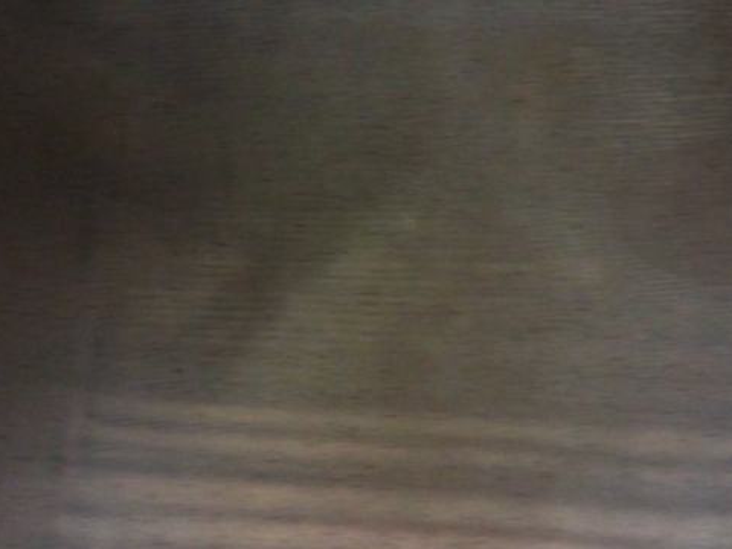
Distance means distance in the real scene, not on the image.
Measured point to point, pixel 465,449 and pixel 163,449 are 7 centimeters apart.
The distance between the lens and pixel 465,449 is 21 centimeters.
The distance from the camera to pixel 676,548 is 20 centimeters.
